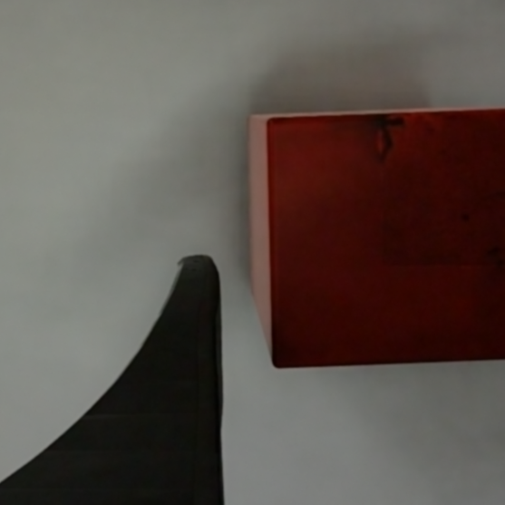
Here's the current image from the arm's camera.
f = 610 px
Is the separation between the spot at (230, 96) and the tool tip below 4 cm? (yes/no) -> No
